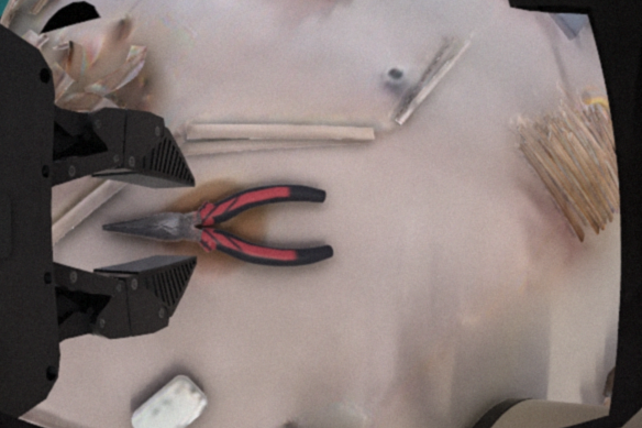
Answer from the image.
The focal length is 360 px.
- how far should the hand go to the side and up or down to be in front of the surface at (x=442, y=292)
[cm] A rough figure will do.
- 19 cm to the right; 6 cm down.
- Sideways and up-down adjustment to point the claw at the surface at (x=355, y=353)? [cm] A rough figure will do.
- 11 cm to the right; 10 cm down.
- What distance along the pointing axis separates the jaws from the surface at (x=355, y=353)? [cm] A rough figure will do.
- 7 cm.
